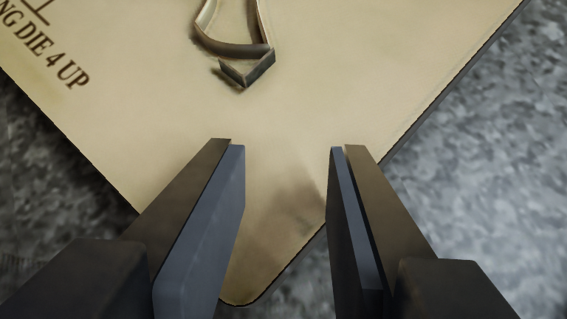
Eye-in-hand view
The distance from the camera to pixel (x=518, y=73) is 12.2 centimeters.
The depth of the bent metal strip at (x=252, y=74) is 9.7 centimeters.
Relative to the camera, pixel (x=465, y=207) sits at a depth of 10.6 centimeters.
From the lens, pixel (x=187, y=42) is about 10.7 centimeters away.
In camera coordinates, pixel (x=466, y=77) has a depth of 12.2 centimeters.
